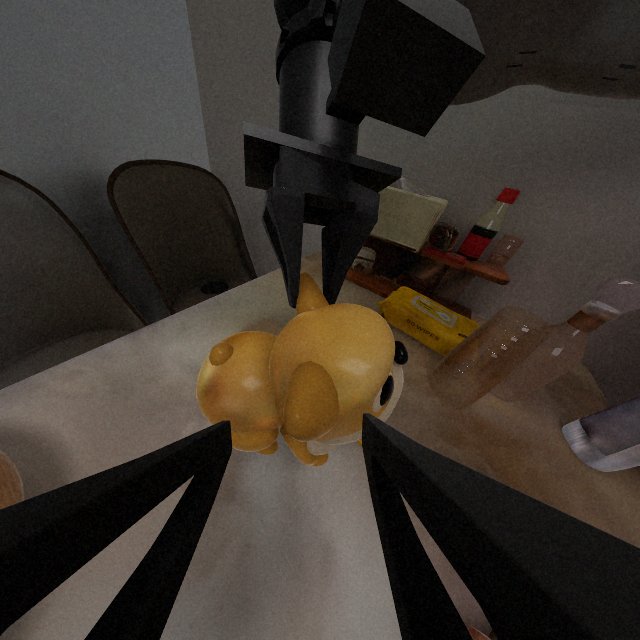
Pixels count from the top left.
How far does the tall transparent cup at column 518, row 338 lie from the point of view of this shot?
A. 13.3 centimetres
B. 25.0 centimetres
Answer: B
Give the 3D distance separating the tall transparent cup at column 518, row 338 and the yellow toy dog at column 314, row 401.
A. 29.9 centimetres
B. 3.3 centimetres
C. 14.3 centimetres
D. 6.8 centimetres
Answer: A
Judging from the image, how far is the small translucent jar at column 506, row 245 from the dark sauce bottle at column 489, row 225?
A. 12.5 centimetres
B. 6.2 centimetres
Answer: B
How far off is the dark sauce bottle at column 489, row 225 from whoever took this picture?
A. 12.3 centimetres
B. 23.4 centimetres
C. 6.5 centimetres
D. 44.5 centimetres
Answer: D
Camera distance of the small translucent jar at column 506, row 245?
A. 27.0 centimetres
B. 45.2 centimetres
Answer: B
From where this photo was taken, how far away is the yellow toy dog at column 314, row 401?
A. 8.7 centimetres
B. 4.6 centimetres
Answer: A
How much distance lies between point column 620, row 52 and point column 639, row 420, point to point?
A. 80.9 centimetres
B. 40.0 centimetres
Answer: B
